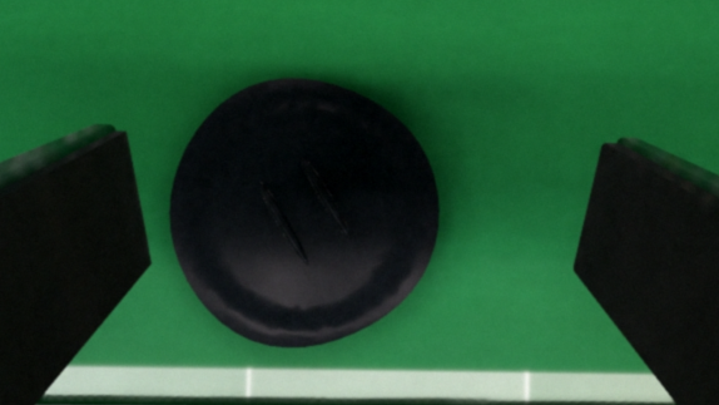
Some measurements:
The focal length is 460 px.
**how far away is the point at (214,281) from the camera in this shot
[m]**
Roughly 0.142 metres

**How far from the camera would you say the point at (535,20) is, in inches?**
Roughly 5.9 inches

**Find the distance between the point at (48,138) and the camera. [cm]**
Roughly 15.0 centimetres

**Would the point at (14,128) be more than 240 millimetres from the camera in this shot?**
No

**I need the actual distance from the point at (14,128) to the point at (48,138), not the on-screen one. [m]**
Roughly 0.011 metres

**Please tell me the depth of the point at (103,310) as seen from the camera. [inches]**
Roughly 3.1 inches

